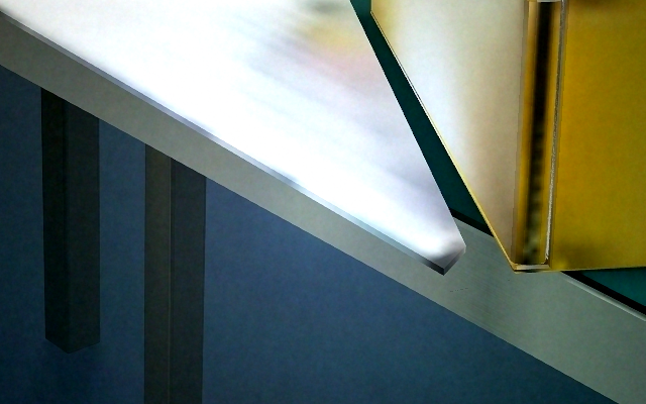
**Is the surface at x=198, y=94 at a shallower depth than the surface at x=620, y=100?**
nope

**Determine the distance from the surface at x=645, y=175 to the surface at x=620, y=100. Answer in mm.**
19 mm

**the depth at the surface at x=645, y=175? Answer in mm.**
471 mm

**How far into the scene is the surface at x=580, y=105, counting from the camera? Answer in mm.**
461 mm

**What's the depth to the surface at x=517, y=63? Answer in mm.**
461 mm

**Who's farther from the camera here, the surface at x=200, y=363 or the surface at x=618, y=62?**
the surface at x=200, y=363

